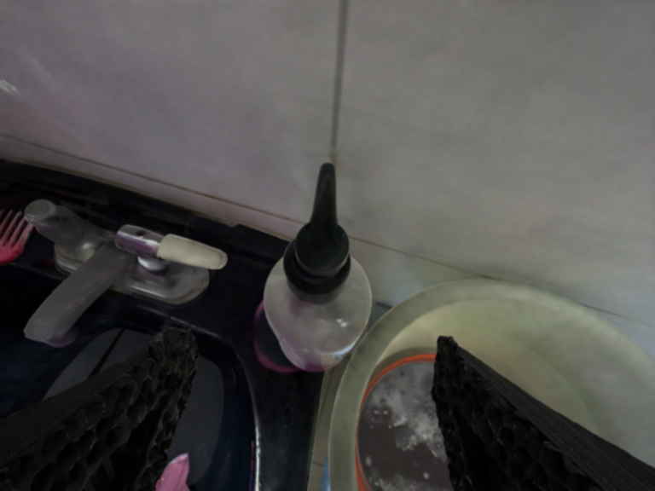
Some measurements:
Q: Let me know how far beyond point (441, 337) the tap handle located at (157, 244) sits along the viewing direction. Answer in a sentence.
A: Taking point (441, 337) as the reference, the tap handle located at (157, 244) is farther away by 14.3 cm.
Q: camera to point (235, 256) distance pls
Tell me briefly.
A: The distance between the lens and point (235, 256) is 32.0 cm.
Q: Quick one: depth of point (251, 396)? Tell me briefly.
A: The camera sees point (251, 396) at a depth of 27.9 cm.
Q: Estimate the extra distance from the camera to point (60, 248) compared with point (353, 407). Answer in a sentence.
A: Relative to the camera, point (60, 248) is deeper than point (353, 407) by 8.7 cm.
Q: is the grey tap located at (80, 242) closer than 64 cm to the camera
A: yes
